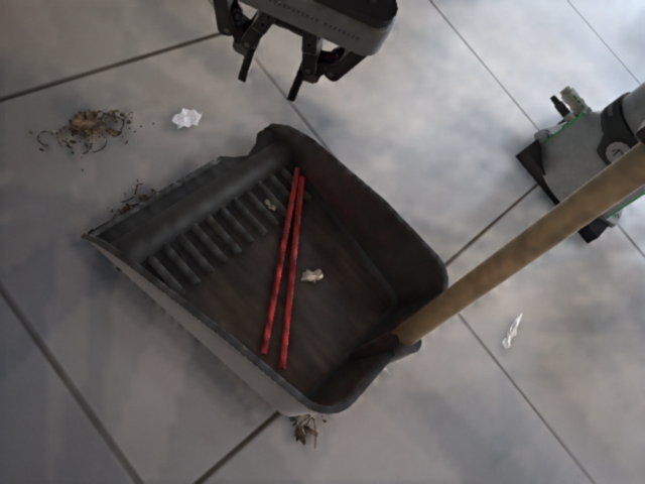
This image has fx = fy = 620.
Operator: What's the z-distance of point (x=522, y=13) from the camera?
Robot: About 1.158 m.
Operator: Is the camera more than 0.3 m away from the red straw at (x=301, y=179)? Answer yes or no.
Robot: Yes.
Operator: How far does the camera sit from point (x=109, y=425)?
Robot: About 0.512 m.
Operator: Estimate how far from the lens the dark grey dustpan at (x=381, y=312) is.
Robot: About 0.642 m.
